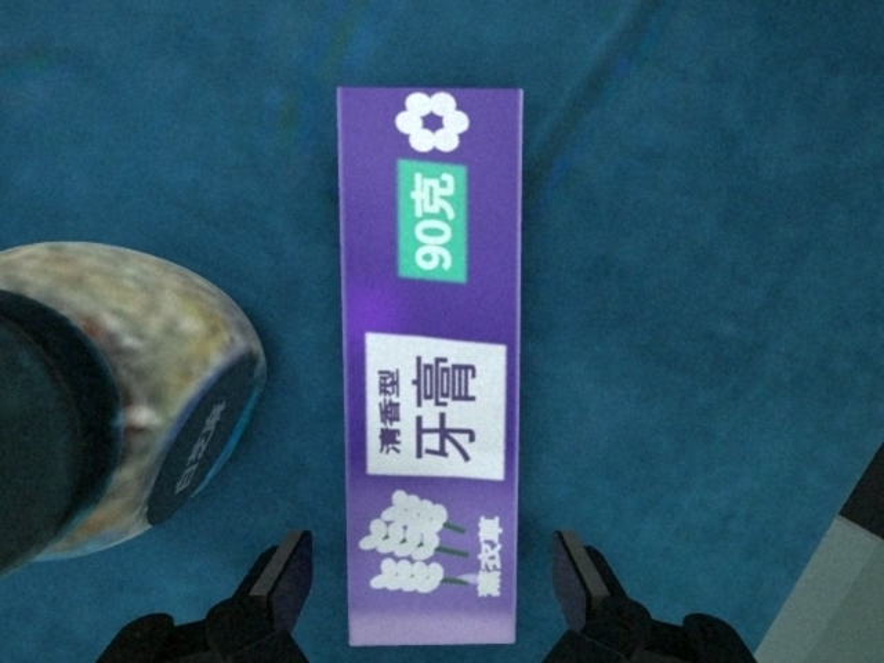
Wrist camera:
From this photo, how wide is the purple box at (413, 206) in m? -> approx. 0.058 m
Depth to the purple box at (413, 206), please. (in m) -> approx. 0.145 m
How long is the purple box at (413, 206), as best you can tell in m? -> approx. 0.186 m
